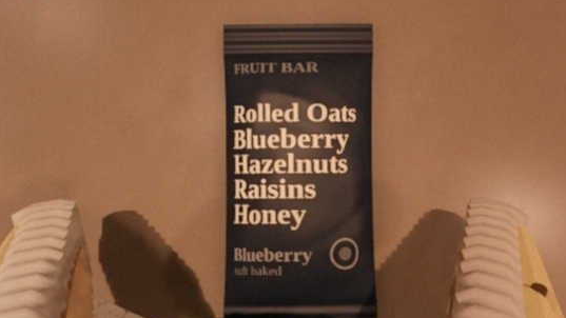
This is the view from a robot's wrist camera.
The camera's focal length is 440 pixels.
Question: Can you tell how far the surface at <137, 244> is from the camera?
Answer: 185 millimeters

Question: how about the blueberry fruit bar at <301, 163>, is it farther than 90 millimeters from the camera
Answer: yep

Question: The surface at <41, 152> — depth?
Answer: 187 millimeters

